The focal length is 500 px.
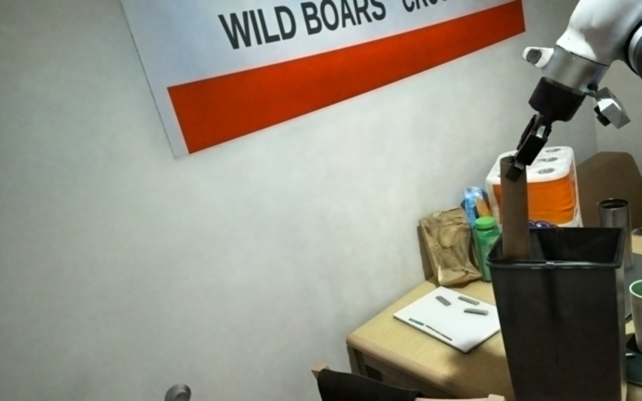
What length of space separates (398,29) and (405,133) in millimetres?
314

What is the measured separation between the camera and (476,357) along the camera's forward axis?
125.4 cm

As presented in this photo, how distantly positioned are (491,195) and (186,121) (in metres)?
0.997

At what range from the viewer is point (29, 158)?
95.9cm

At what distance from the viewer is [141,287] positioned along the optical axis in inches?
43.67

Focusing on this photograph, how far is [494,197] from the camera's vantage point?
1.616 meters

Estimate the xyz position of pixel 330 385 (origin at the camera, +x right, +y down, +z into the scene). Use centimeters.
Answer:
(2.2, 42.4, 115.1)

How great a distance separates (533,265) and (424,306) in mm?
648

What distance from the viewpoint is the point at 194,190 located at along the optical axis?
3.824ft

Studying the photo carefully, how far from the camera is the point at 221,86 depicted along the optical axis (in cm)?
118.0

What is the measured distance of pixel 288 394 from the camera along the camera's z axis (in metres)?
1.379

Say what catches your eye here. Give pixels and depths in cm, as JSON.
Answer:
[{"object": "cardboard tube", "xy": [512, 197], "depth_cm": 90.0}, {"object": "brown bag", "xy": [450, 272], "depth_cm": 158.2}, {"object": "white rectangular slab", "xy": [438, 311], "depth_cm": 147.2}]

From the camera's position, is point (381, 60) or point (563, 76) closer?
point (563, 76)

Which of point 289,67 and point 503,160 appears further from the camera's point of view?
point 289,67

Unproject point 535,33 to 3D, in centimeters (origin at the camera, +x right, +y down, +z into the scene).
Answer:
(84.0, -65.5, 197.0)

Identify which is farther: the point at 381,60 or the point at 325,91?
the point at 381,60

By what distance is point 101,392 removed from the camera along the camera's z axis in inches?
42.31

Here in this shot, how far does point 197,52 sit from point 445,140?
90.3 centimetres
